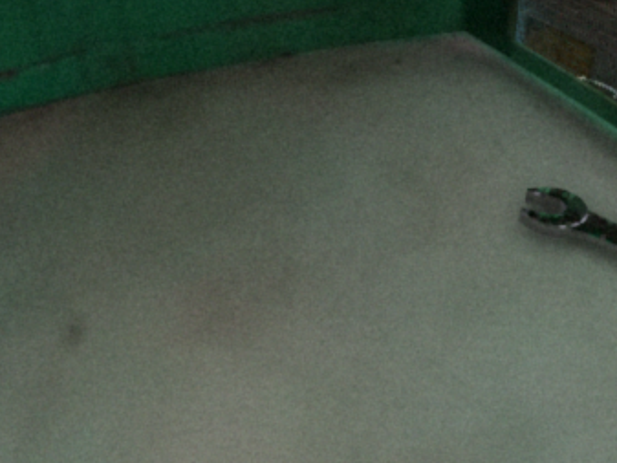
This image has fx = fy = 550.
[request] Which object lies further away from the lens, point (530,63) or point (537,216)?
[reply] point (530,63)
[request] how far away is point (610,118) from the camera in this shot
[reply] about 22.8 cm
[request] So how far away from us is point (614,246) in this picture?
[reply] about 15.7 cm
